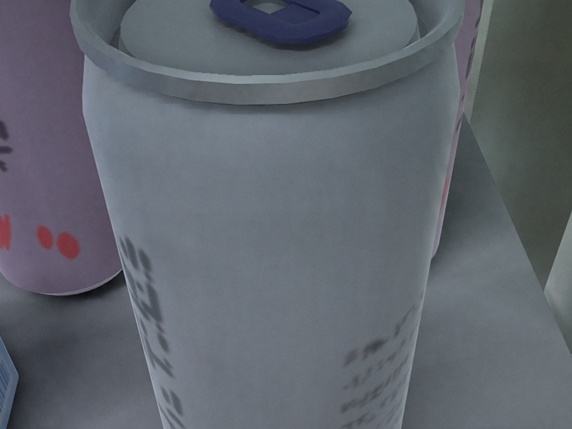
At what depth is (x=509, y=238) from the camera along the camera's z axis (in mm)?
258

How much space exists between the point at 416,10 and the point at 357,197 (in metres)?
0.034

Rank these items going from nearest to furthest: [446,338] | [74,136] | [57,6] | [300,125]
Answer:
[300,125] → [57,6] → [74,136] → [446,338]

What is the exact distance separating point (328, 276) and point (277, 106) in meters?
0.026

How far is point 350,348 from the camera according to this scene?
0.099 m

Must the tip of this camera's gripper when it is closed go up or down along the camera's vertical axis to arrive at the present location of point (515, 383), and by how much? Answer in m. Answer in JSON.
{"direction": "down", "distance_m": 0.047}

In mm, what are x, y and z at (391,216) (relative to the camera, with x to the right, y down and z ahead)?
(14, 0, 85)

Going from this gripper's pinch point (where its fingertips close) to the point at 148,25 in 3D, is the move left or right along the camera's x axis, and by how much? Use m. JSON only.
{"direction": "left", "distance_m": 0.017}

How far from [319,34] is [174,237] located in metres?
0.032

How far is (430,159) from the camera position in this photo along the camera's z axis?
0.085m

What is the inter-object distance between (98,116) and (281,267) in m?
0.030

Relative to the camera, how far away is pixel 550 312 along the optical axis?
230mm

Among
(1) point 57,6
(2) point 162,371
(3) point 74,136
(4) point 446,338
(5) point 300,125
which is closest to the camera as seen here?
(5) point 300,125

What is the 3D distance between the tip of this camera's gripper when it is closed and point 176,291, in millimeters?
22

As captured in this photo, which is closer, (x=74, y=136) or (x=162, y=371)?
(x=162, y=371)

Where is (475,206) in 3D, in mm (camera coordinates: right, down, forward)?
(78, -3, 273)

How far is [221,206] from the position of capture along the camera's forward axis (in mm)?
78

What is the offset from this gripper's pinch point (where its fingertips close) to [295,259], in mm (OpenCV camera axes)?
(3, 0, 7)

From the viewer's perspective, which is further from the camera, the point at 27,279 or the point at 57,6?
the point at 27,279

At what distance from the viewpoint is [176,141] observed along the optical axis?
7.6 centimetres

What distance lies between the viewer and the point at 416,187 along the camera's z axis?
0.281 ft

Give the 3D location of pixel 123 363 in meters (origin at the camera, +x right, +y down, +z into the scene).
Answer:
(-0.054, 0.049, 0.216)

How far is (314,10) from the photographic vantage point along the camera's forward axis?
87 mm

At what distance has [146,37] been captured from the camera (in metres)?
0.086

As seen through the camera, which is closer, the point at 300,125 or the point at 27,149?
the point at 300,125

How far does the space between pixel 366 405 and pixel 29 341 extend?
0.150 metres

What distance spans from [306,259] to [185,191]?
0.018m
